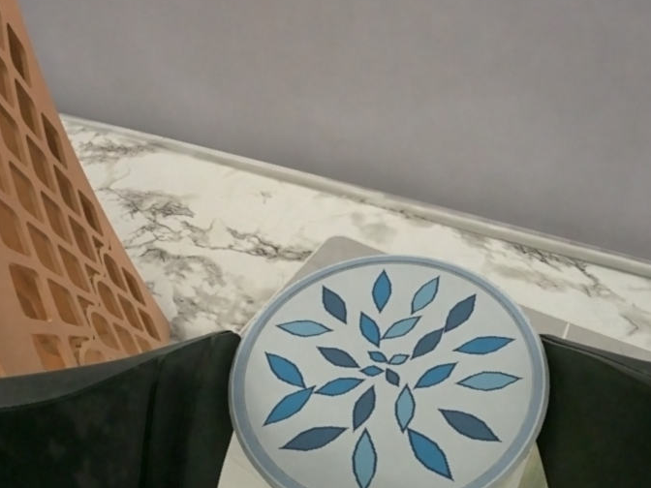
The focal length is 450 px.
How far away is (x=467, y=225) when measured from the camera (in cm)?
34.2

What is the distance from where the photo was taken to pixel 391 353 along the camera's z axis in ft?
0.29

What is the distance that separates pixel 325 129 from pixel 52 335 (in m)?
0.27

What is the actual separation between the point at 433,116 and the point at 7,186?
26.9 cm

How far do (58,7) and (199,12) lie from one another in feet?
0.87

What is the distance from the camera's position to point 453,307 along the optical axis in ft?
0.31

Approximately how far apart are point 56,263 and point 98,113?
1.517ft

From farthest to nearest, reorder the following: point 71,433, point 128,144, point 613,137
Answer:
point 128,144 → point 613,137 → point 71,433

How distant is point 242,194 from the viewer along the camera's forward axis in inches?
15.87

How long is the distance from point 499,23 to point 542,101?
0.06 meters

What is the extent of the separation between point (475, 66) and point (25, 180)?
26.2 cm

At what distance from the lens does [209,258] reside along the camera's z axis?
13.78 inches

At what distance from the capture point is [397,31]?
0.28 meters

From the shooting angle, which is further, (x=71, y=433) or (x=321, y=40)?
(x=321, y=40)

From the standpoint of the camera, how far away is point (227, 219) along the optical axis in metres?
0.38

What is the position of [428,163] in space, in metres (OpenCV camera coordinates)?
(0.079, -0.062, 0.340)

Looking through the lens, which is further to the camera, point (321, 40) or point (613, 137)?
point (321, 40)

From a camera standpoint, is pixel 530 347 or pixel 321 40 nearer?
pixel 530 347

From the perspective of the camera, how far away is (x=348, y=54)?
0.31 metres

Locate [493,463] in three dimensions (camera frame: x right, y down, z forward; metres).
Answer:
(0.027, 0.038, 0.067)

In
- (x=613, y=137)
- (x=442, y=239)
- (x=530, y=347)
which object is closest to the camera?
(x=530, y=347)

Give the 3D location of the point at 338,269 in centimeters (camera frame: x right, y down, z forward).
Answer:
(0.3, 0.6, 10.7)

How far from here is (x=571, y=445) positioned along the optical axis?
69mm
